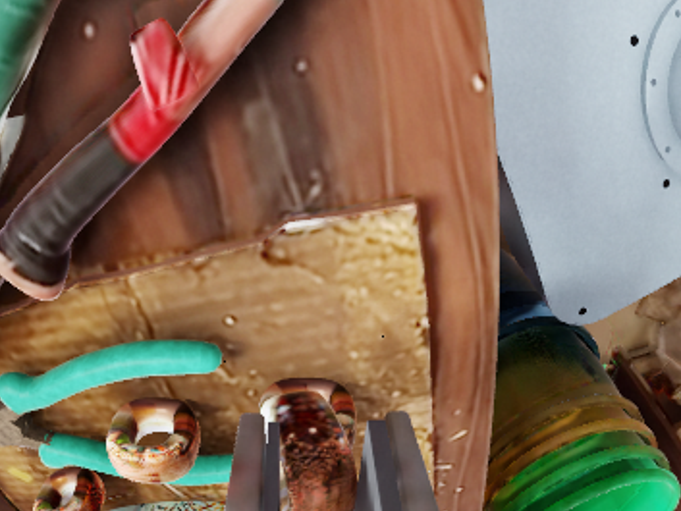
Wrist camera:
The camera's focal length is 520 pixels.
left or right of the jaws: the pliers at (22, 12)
Left.
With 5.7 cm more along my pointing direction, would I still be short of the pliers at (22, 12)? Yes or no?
No.
